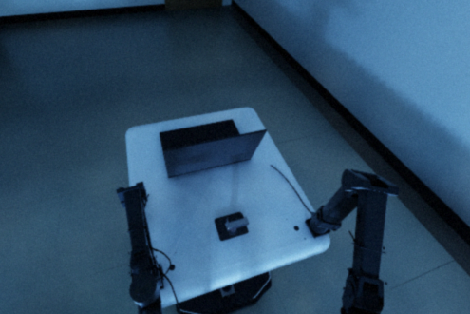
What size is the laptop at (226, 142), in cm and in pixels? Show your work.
Physical span ≈ 37.8 cm
Edge pixels: (163, 155), (263, 135)
Span in pixels = √((263 - 163)² + (155 - 135)²) = 102 px
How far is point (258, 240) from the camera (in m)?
0.920
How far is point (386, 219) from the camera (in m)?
1.788
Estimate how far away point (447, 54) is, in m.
1.584
